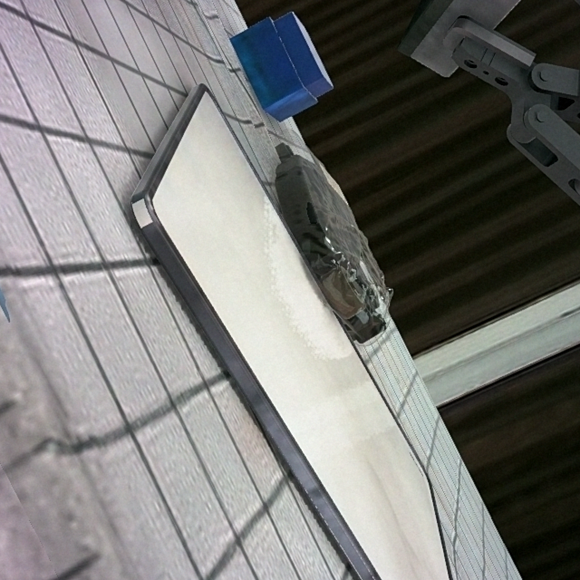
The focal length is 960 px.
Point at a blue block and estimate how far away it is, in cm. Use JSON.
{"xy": [283, 50], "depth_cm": 74.2}
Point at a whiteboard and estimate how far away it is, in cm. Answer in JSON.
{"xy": [231, 275], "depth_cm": 39.9}
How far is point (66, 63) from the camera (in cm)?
35.1
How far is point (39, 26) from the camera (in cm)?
34.2
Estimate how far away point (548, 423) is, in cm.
120.9
